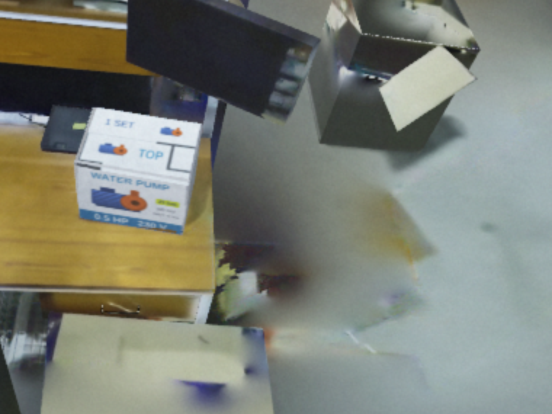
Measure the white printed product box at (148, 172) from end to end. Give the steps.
Physical size ≈ 29.8 cm
Endpoints: (74, 160), (194, 180)
Size in pixels = sqrt((194 - 74)^2 + (180 - 160)^2) = 122 px
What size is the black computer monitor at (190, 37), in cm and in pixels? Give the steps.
Physical size ≈ 44.2 cm
Endpoints: (128, 13), (303, 83)
Size in pixels = sqrt((303 - 128)^2 + (83 - 13)^2) = 188 px
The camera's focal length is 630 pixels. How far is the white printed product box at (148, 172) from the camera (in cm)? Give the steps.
Depth = focal length * physical size / size in pixels = 630 * 29.8 / 122 = 153.9 cm
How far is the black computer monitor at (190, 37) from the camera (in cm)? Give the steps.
Depth = focal length * physical size / size in pixels = 630 * 44.2 / 188 = 148.1 cm
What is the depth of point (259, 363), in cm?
172.0
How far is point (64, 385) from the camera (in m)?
1.583
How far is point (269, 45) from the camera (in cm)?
137.5
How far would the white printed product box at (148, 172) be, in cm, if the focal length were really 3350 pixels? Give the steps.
Depth = focal length * physical size / size in pixels = 3350 * 29.8 / 122 = 818.3 cm
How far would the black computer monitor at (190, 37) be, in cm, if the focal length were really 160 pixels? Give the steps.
Depth = focal length * physical size / size in pixels = 160 * 44.2 / 188 = 37.6 cm
